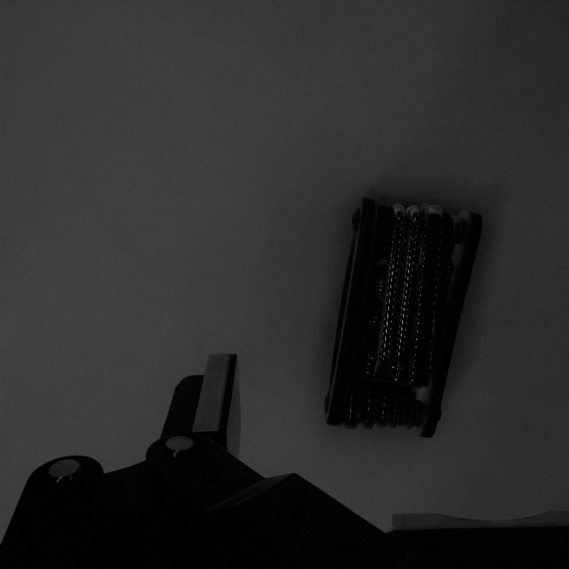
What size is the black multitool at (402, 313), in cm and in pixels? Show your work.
Actual size ≈ 8.3 cm
Edge pixels: (385, 427), (419, 208)
Size in pixels = √((419 − 385)² + (427 − 208)²) = 222 px
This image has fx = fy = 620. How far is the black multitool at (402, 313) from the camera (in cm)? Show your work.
Distance from the camera = focal length × actual size ÷ size in pixels = 620 × 8.3 ÷ 222 = 23.2 cm
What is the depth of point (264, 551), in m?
0.082
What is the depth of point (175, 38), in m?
0.218
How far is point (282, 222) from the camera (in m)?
0.238
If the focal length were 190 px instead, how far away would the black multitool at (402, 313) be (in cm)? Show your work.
Distance from the camera = focal length × actual size ÷ size in pixels = 190 × 8.3 ÷ 222 = 7.1 cm
